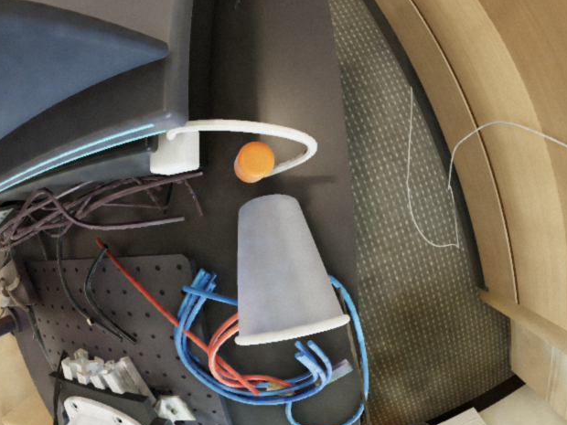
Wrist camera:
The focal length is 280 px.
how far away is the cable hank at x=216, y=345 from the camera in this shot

about 0.226 meters

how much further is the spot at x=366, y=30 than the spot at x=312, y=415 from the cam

about 0.644 meters

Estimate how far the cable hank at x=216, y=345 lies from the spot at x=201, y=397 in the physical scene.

about 0.103 meters

